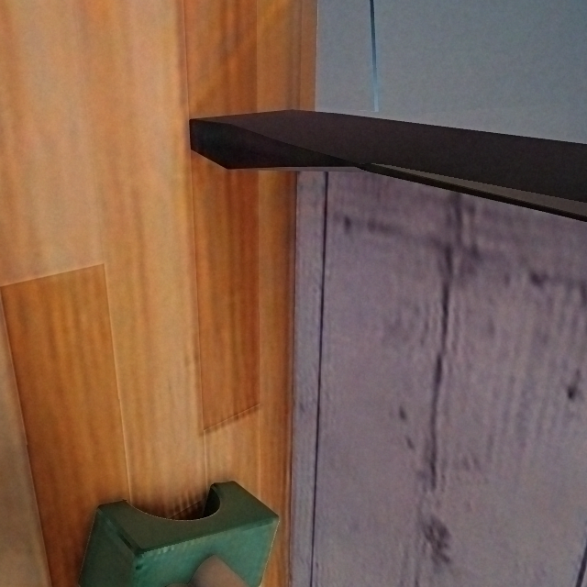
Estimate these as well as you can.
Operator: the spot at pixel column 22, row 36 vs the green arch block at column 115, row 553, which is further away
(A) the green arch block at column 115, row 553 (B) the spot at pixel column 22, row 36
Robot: A
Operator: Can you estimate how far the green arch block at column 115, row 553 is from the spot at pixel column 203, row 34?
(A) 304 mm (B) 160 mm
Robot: B
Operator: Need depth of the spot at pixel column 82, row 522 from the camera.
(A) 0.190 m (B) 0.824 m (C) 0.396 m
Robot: A
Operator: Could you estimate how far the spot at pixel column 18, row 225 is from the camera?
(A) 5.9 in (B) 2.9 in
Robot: A
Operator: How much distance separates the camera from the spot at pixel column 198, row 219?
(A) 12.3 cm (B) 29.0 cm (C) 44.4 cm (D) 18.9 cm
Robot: D
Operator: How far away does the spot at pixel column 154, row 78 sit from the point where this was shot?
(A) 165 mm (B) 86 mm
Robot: A
